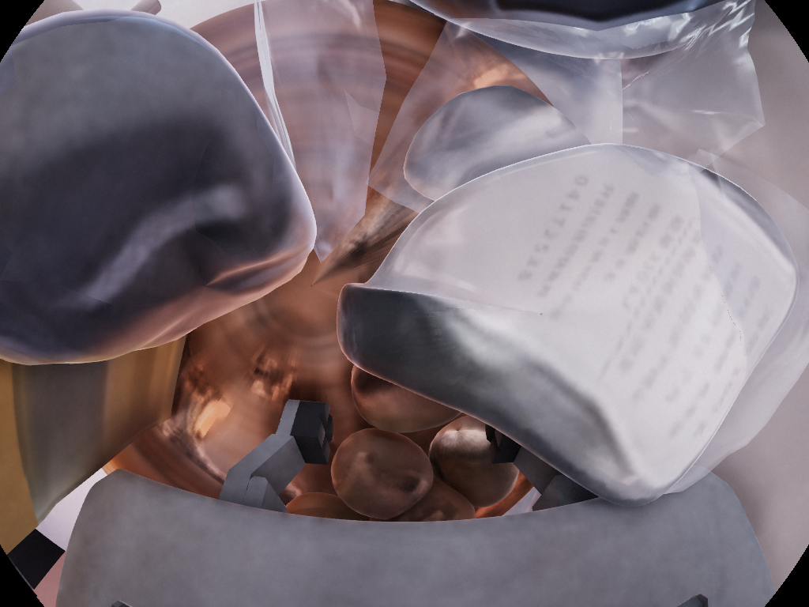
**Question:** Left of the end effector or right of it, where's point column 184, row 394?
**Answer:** left

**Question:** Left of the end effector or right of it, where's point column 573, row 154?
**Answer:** right

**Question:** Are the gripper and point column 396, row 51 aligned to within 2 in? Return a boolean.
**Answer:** False

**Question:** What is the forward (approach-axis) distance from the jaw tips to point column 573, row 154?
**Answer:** Around 0.2 in to go.

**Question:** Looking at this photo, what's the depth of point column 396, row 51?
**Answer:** Maybe 5.3 in.

